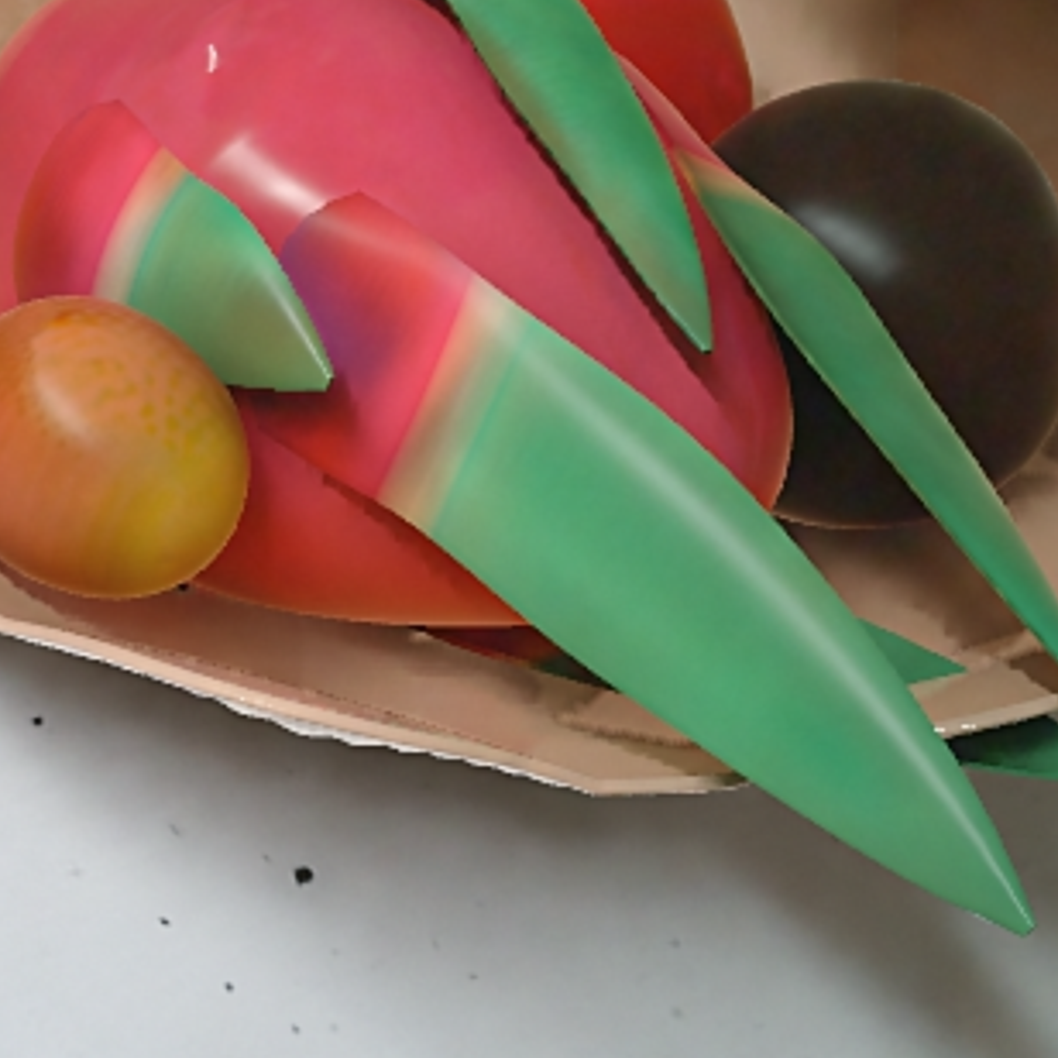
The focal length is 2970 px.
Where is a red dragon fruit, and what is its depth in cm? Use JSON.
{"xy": [475, 437], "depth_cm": 35.0}
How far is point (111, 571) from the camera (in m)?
0.356
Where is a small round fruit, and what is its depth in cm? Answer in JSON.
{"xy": [128, 475], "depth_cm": 34.9}
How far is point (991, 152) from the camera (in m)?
0.396
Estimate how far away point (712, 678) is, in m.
0.333
